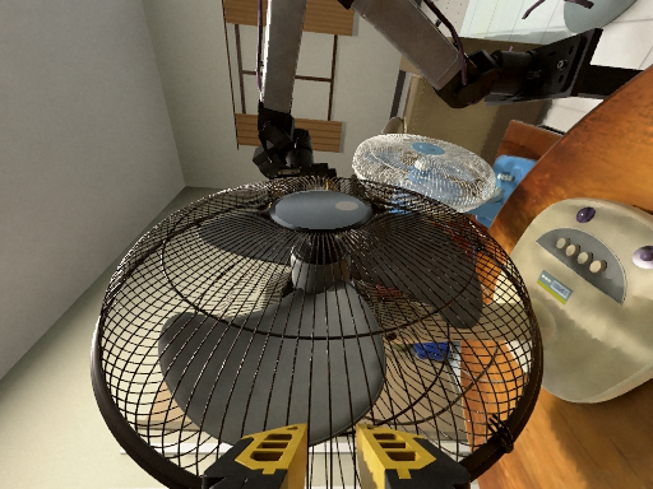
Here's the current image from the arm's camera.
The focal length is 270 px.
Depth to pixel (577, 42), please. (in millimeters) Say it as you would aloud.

Three hundred seventy-four millimetres

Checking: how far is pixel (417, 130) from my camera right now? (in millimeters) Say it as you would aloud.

One thousand three hundred ten millimetres

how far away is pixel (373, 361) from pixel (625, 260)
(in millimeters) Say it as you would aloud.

Three hundred seventeen millimetres

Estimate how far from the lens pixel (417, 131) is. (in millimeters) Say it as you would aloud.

One thousand three hundred thirteen millimetres

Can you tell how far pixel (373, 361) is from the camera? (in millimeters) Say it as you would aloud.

One hundred ninety-eight millimetres

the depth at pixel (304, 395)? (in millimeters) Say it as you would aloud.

One hundred eighty-eight millimetres

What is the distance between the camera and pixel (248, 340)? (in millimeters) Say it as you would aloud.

Two hundred forty-one millimetres

